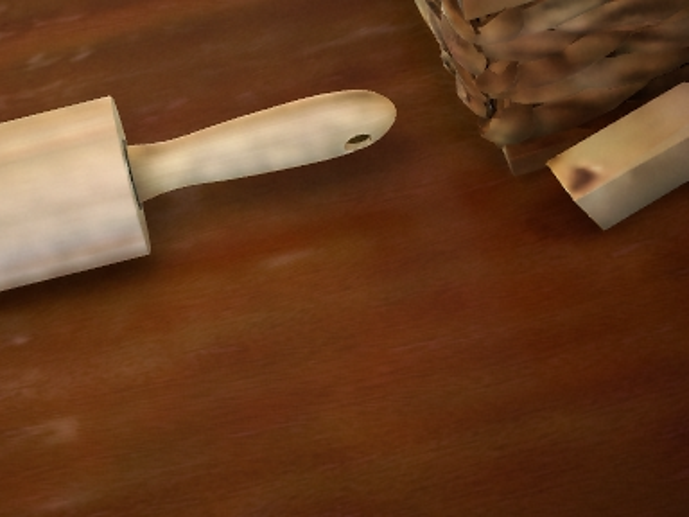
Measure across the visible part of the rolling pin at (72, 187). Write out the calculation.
Actual size ~ 5.7 cm
Endpoints: (53, 109), (93, 268)
Size in the image = sqrt((93 - 53)**2 + (268 - 109)**2) = 164 px
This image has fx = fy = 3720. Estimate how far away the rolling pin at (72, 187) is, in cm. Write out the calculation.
Distance = focal length * actual size / size in the image = 3720 * 5.7 / 164 = 129.3 cm
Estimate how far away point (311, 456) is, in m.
1.239
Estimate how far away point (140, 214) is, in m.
1.306
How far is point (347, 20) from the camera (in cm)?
138.8
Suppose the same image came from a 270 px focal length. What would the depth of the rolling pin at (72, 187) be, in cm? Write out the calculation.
Distance = focal length * actual size / size in the image = 270 * 5.7 / 164 = 9.4 cm
